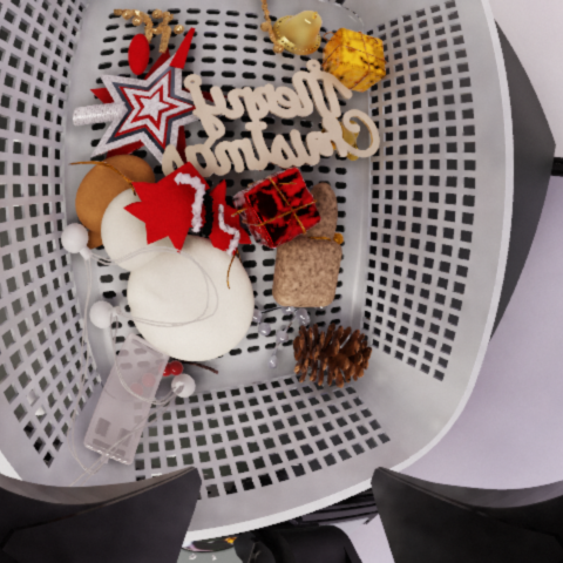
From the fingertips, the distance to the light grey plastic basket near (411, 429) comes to 4.4 inches.
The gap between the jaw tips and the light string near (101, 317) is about 5.2 inches.
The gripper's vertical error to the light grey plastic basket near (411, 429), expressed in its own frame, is 1.6 inches down.
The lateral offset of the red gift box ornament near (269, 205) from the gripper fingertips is 0.3 inches to the left.
